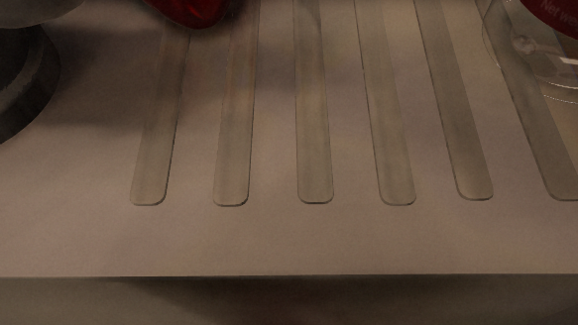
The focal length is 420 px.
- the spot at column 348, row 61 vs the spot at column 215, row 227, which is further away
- The spot at column 348, row 61.
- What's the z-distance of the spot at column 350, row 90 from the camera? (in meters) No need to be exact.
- Roughly 0.11 meters.
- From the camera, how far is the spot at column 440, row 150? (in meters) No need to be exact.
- Roughly 0.10 meters.
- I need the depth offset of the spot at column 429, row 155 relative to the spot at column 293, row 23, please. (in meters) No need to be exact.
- Roughly -0.02 meters.
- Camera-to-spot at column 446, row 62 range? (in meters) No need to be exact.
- Roughly 0.11 meters.
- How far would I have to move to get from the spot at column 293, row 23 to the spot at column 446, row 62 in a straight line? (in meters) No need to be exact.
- Roughly 0.04 meters.
